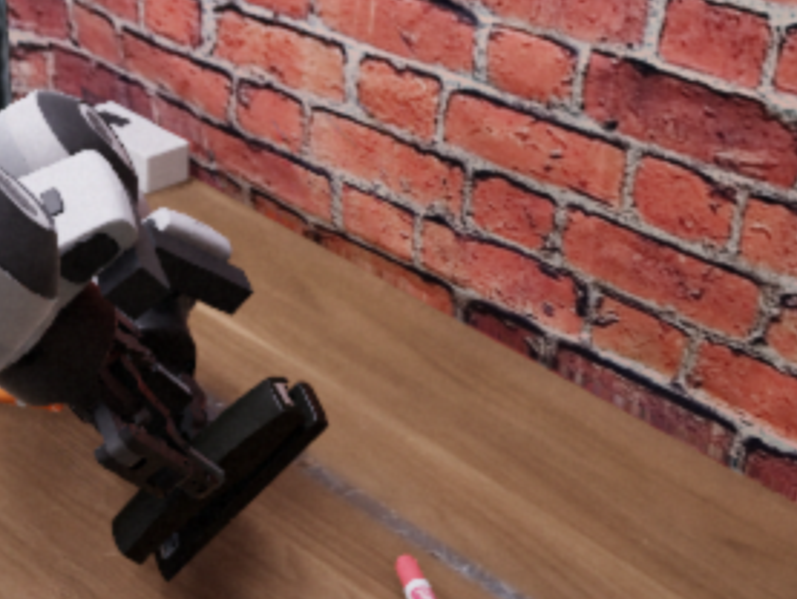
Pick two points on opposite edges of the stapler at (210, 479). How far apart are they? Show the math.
Real span ≈ 15.5 cm
Endpoints: (129, 559), (310, 383)
Apparent span = √((310 - 129)² + (559 - 383)²) = 252 px
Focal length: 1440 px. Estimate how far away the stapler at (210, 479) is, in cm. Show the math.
Distance = focal length × real span / apparent span = 1440 × 15.5 / 252 = 88.6 cm
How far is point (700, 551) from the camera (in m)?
1.09
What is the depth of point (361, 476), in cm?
114.8
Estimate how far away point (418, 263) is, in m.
1.38
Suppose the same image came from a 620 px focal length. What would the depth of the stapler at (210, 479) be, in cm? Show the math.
Distance = focal length × real span / apparent span = 620 × 15.5 / 252 = 38.1 cm
